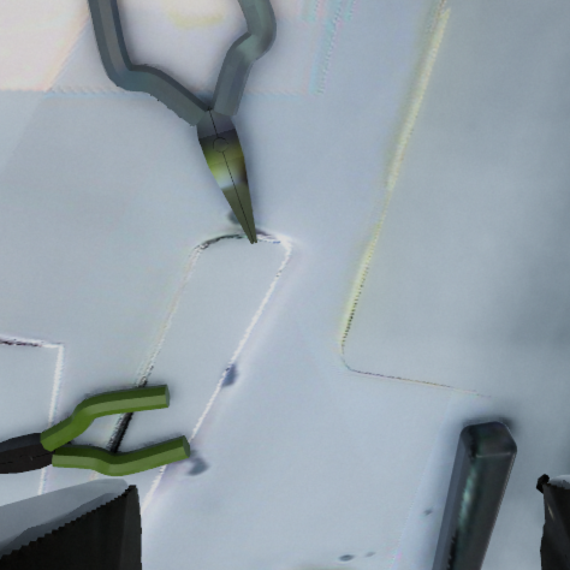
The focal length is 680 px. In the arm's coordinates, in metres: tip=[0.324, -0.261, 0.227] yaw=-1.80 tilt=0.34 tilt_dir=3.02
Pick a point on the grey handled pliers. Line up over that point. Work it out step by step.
Grey handled pliers: pixel (225, 168)
Going straight down, the gripper lands at: (279, 107)
Offset right in the image ~ -0.018 m
Offset up in the image ~ -0.020 m
Image right, in the arm's axes = (cos(yaw), sin(yaw)) = (cos(-1.80), sin(-1.80)) = (-0.227, -0.974)
Image up, in the arm's axes = (-sin(yaw), cos(yaw)) = (0.974, -0.227)
Move = offset right * image right + offset up * image up = -0.018 * (-0.227, -0.974) + (-0.020) * (0.974, -0.227) = (-0.015, 0.022) m
New position = tip + move = (0.324, -0.261) + (-0.015, 0.022) = (0.309, -0.239) m
Length of the move = sqrt((-0.015)**2 + 0.022**2) = 0.027 m
Lined up to begin with (within 0.02 m)? 0.027 >= 0.02, so no
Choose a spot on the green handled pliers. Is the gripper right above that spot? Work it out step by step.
Green handled pliers: pixel (120, 402)
Going straight down, the gripper lands at: (279, 107)
Offset right in the image ~ -0.062 m
Offset up in the image ~ -0.117 m
Image right, in the arm's axes = (cos(yaw), sin(yaw)) = (cos(-1.80), sin(-1.80)) = (-0.227, -0.974)
Image up, in the arm's axes = (-sin(yaw), cos(yaw)) = (0.974, -0.227)
Move = offset right * image right + offset up * image up = -0.062 * (-0.227, -0.974) + (-0.117) * (0.974, -0.227) = (-0.100, 0.087) m
New position = tip + move = (0.324, -0.261) + (-0.100, 0.087) = (0.224, -0.174) m
Length of the move = sqrt((-0.100)**2 + 0.087**2) = 0.133 m
Lined up (within 0.02 m)? 0.133 >= 0.02, so no
